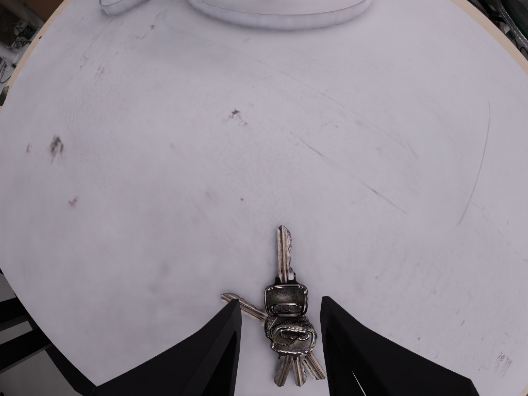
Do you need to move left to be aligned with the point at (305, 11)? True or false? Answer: False
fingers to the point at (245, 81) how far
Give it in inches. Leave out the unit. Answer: 5.0
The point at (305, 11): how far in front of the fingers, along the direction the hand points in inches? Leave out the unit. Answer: 2.9
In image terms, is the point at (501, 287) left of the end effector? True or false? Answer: False
